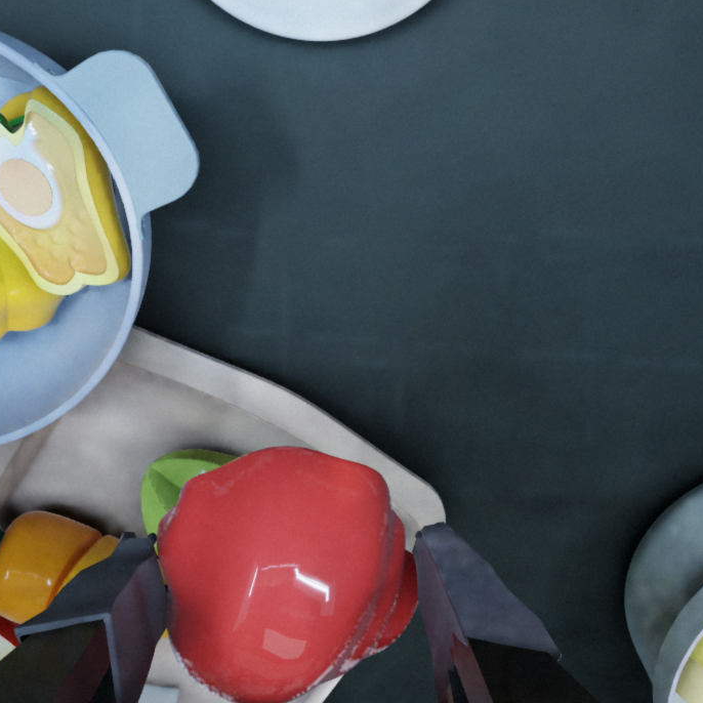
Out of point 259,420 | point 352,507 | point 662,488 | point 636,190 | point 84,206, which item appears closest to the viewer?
point 352,507

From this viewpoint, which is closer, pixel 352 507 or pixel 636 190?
pixel 352 507

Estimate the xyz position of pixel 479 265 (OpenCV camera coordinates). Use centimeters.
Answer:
(4.3, -2.9, 25.7)

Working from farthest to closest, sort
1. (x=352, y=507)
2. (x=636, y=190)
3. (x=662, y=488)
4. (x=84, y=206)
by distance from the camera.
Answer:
(x=662, y=488) > (x=636, y=190) > (x=84, y=206) > (x=352, y=507)

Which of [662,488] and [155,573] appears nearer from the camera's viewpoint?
[155,573]

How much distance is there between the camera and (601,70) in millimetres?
231

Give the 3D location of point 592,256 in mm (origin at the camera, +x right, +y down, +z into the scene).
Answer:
(81, -33, 257)

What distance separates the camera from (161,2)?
8.54 inches

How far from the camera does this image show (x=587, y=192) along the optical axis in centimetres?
24.7

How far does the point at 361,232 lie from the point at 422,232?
20mm

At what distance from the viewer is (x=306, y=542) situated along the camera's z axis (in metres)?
0.129

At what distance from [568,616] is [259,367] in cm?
16.1

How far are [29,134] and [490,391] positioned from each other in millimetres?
173

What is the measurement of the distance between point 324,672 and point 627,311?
17.8cm

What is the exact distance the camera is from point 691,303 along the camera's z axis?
266 millimetres

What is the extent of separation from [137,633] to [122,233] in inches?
4.38

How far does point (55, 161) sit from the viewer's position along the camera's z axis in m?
0.198

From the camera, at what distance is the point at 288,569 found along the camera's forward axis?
128 mm

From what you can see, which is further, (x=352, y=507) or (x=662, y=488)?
(x=662, y=488)

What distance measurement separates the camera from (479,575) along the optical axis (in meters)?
0.137

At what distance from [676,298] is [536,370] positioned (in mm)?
54

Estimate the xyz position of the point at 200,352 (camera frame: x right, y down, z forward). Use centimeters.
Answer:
(-5.3, -0.1, 26.6)

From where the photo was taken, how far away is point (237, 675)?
0.132 m
